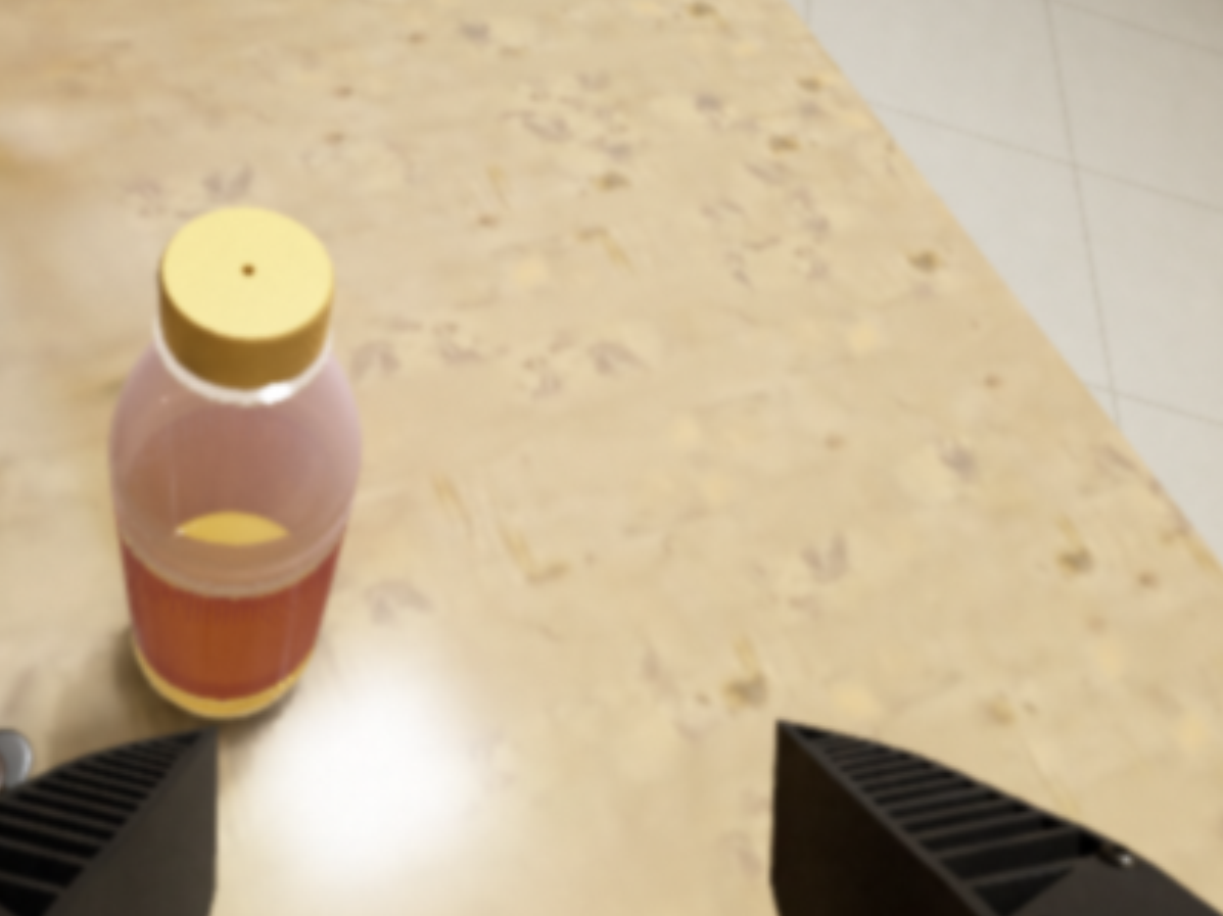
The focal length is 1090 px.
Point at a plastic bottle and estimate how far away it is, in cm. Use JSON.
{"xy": [252, 488], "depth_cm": 20.9}
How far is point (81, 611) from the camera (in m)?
0.334
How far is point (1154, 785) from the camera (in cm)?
37.5
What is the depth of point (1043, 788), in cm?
36.6
